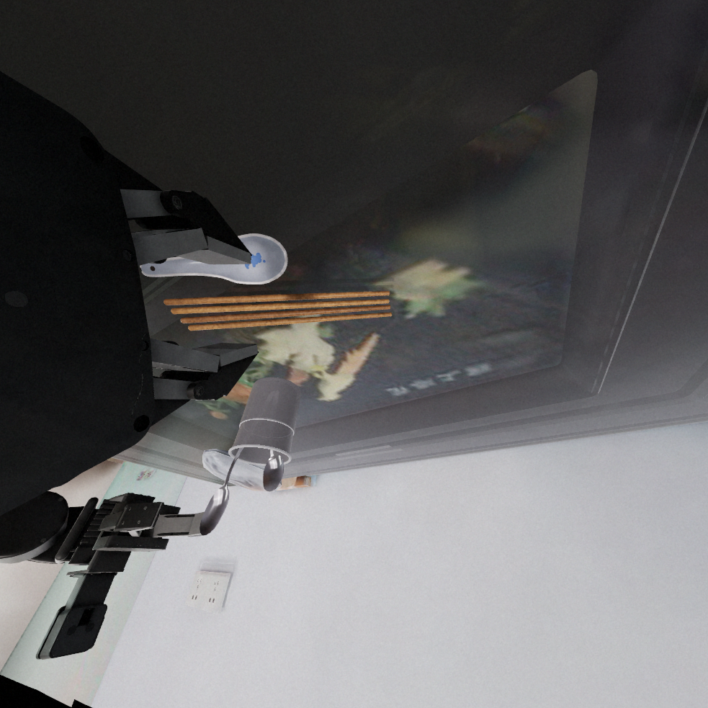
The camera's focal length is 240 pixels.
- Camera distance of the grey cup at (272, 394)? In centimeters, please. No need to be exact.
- about 33 cm
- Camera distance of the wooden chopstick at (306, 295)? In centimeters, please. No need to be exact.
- about 24 cm
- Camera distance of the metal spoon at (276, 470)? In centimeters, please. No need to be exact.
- about 29 cm
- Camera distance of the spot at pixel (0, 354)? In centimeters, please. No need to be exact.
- about 4 cm
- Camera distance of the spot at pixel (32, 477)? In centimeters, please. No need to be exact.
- about 4 cm
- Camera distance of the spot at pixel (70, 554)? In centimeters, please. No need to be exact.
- about 31 cm
